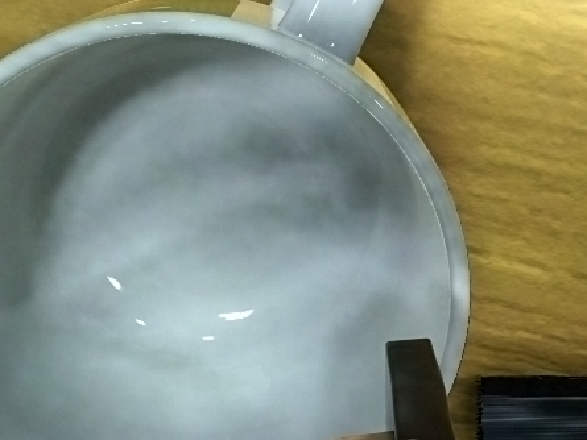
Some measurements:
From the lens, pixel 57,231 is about 0.30 m away.
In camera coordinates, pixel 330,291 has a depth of 0.30 m.
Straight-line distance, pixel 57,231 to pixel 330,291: 0.08 m.
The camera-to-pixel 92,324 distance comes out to 0.30 m.
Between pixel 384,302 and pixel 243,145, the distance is 0.06 m.
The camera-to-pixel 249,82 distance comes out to 0.29 m.
